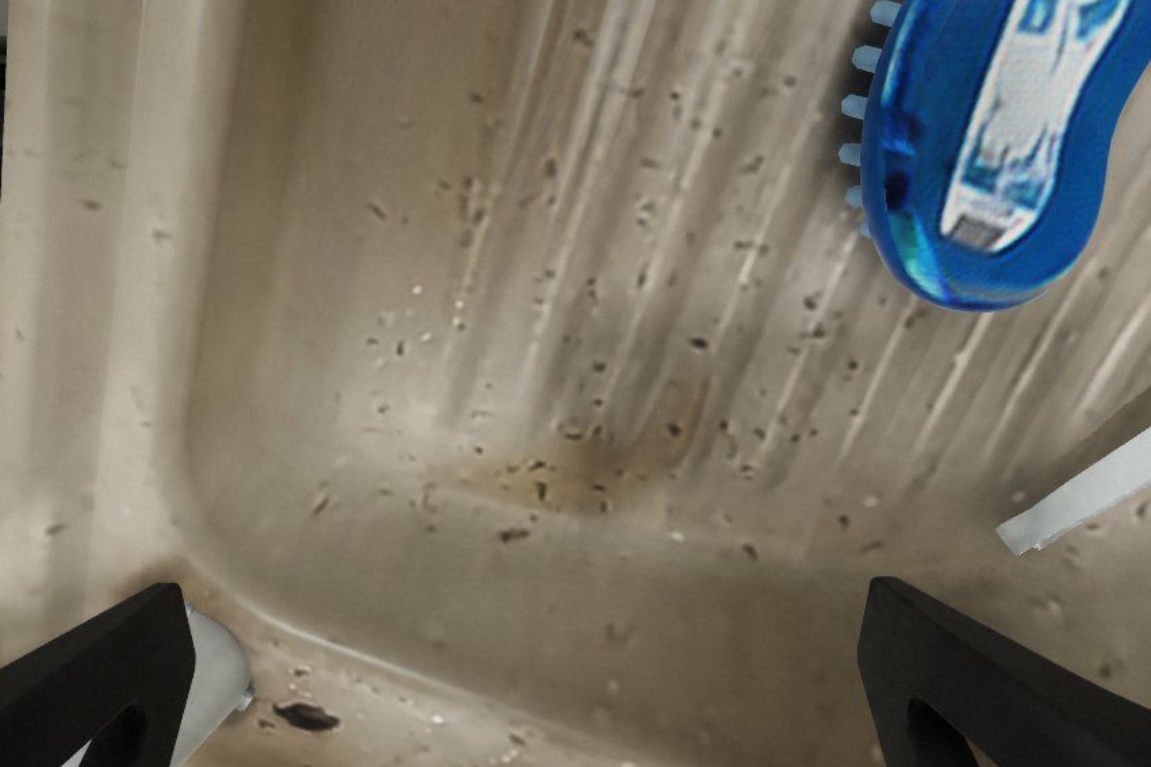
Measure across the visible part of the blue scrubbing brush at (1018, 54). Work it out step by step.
Physical span ~ 6.0 cm
Edges: (882, 0), (1129, 99)
Span in pixels = sqrt((1129 - 882)**2 + (99 - 0)**2) = 266 px
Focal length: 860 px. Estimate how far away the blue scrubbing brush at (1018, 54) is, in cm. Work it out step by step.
Distance = focal length * physical span / span in pixels = 860 * 6.0 / 266 = 19.4 cm
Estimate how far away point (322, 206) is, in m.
0.24
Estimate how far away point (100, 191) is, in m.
0.20
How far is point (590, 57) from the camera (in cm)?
22.8
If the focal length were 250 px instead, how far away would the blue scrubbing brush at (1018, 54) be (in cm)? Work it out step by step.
Distance = focal length * physical span / span in pixels = 250 * 6.0 / 266 = 5.6 cm
